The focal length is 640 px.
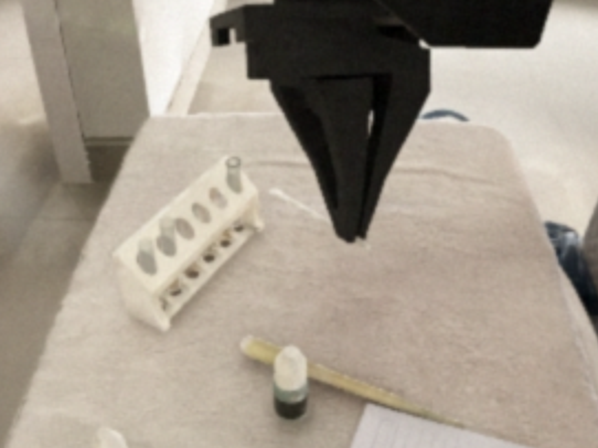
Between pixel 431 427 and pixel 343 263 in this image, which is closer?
pixel 431 427

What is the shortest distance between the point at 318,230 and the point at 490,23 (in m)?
0.375

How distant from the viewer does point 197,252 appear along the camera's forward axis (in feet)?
1.526

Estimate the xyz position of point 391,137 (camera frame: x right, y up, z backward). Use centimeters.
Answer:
(3.7, 3.5, -25.5)

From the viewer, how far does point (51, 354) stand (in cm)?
43.1

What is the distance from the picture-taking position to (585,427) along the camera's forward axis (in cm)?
38.7

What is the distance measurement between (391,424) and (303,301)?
0.406ft

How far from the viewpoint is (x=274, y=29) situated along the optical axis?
22.0 cm

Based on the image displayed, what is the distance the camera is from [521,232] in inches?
21.08

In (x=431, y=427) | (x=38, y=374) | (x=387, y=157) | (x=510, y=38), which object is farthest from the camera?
(x=38, y=374)

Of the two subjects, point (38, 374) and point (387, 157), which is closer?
point (387, 157)

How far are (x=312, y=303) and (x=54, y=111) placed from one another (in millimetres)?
1563

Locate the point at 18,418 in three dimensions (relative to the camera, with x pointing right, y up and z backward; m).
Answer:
(-0.188, -0.130, -0.390)

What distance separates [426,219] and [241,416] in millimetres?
247

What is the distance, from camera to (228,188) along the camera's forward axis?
49.9 centimetres

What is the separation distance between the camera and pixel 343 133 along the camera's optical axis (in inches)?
9.66

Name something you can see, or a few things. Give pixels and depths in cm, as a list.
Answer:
- yellowish pipette (367, 391): 40.2 cm
- white test tube rack (204, 228): 47.3 cm

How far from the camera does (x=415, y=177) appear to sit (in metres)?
0.596
